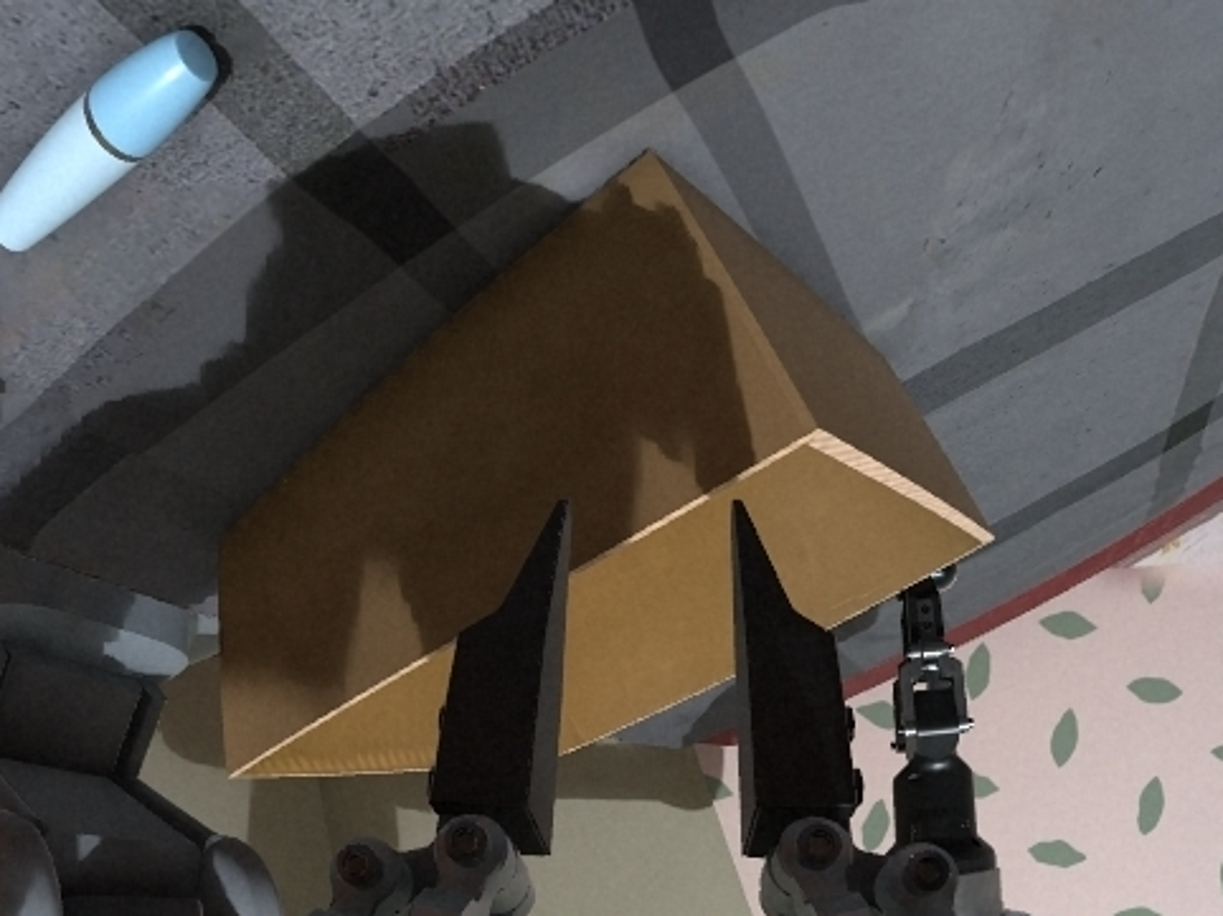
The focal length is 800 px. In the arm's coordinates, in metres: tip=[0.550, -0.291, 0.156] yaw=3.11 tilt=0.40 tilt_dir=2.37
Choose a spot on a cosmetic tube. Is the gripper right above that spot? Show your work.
Cosmetic tube: pixel (54, 171)
Where the gripper would land: (508, 72)
Offset right in the picture ~ -0.130 m
Offset up in the picture ~ 0.027 m (measured parallel to the ground, though from here the point appears below the landing spot)
Picture right, in the arm's axes = (cos(yaw), sin(yaw)) = (cos(3.11), sin(3.11)) = (-1.000, 0.032)
Picture up, in the arm's axes = (-sin(yaw), cos(yaw)) = (-0.032, -1.000)
Move = offset right * picture right + offset up * picture up = -0.130 * (-1.000, 0.032) + 0.027 * (-0.032, -1.000) = (0.129, -0.031) m
Goal = tip + move = (0.550, -0.291) + (0.129, -0.031) = (0.679, -0.322) m
Distance to move = sqrt(0.129**2 + (-0.031)**2) = 0.133 m
Lined up (within 0.02 m)? 0.133 >= 0.02, so no
